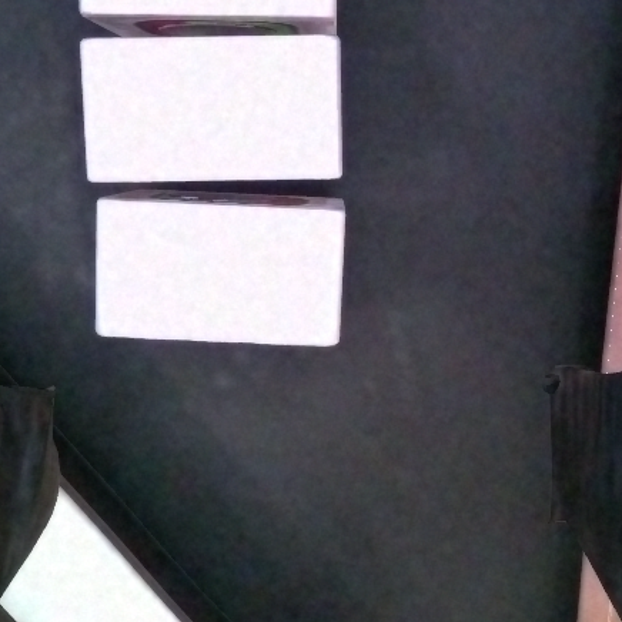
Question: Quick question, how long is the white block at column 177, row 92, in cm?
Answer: 3.7

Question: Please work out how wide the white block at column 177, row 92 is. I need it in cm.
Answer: 2.0

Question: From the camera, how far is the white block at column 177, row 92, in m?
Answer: 0.155

